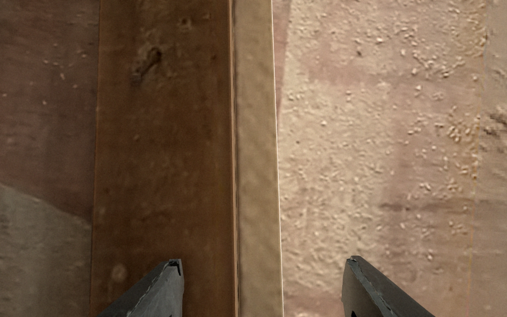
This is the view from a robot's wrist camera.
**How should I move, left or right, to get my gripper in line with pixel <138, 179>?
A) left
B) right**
A) left

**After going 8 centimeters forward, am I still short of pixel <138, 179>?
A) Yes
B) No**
B) No

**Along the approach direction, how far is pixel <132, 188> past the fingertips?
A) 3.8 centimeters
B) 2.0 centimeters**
A) 3.8 centimeters

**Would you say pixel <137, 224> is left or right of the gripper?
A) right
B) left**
B) left

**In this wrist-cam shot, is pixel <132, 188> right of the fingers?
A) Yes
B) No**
B) No

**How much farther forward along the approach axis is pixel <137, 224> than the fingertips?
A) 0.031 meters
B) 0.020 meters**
A) 0.031 meters

